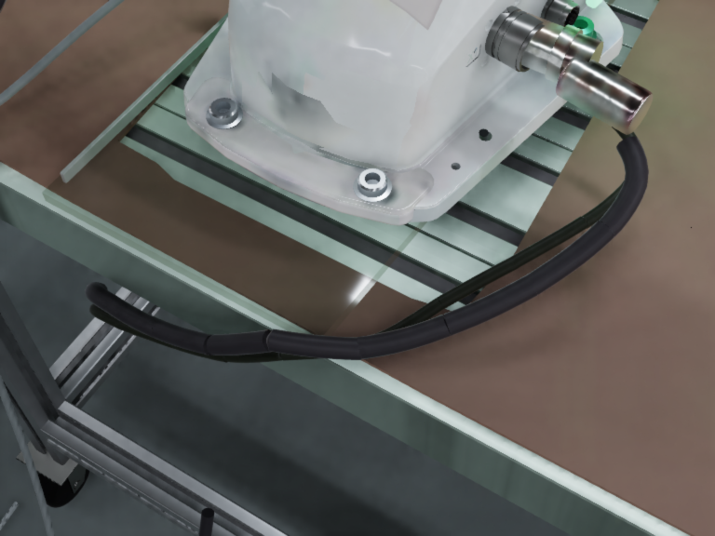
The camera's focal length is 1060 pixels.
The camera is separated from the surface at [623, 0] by 57.9 cm.
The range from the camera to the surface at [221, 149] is 47.8 cm.
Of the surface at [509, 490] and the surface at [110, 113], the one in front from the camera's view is the surface at [509, 490].
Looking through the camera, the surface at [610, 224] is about 43.1 cm away.
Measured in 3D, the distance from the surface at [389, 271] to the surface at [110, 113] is 17.0 cm.
